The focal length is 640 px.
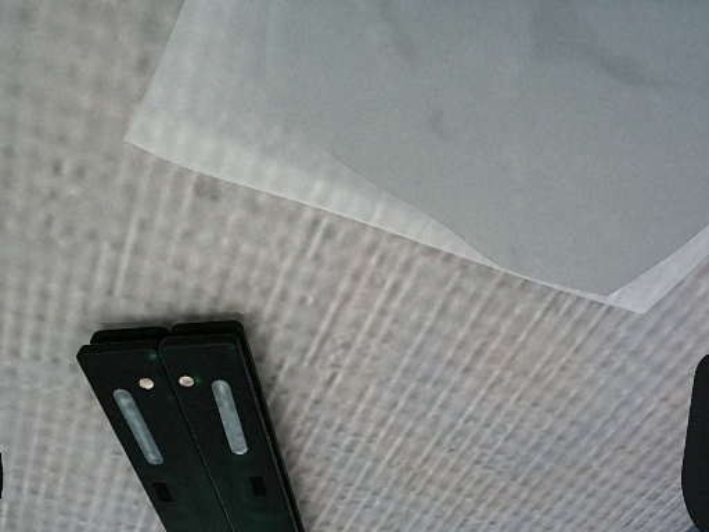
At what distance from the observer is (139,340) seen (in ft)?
0.816

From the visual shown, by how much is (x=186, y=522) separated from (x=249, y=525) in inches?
1.17

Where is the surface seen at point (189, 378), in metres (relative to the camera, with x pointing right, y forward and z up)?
(-0.063, 0.246, -0.043)

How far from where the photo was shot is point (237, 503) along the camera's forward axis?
0.293 meters

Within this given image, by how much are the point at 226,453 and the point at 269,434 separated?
0.066 ft

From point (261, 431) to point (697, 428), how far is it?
8.22 inches

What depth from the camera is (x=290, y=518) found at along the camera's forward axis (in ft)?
0.985

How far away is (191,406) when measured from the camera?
0.255 meters

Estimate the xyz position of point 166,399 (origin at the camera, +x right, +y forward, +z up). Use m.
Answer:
(-0.074, 0.253, -0.053)

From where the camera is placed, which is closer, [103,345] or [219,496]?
[103,345]

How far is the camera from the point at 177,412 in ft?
0.844

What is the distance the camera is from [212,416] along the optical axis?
0.259m

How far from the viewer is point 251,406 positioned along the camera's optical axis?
0.838 feet

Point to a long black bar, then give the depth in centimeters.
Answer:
[171, 441], 26.8 centimeters

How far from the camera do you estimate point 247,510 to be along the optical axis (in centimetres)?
29.6

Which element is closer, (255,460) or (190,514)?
(255,460)

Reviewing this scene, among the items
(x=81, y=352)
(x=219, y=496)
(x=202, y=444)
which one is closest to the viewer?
(x=81, y=352)

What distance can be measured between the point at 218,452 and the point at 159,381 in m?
0.046
